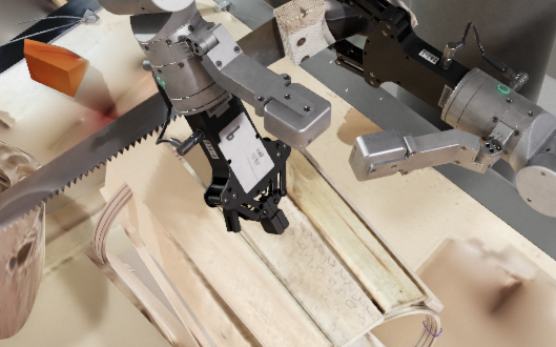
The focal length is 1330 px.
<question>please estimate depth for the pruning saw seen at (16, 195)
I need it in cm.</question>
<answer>121.8 cm</answer>
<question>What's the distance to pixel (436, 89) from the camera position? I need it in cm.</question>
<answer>126.2 cm</answer>
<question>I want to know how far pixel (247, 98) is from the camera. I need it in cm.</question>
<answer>107.7 cm</answer>
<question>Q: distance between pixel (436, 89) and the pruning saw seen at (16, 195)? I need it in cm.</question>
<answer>40.2 cm</answer>
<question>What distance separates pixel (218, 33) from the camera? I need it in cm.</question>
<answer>108.7 cm</answer>
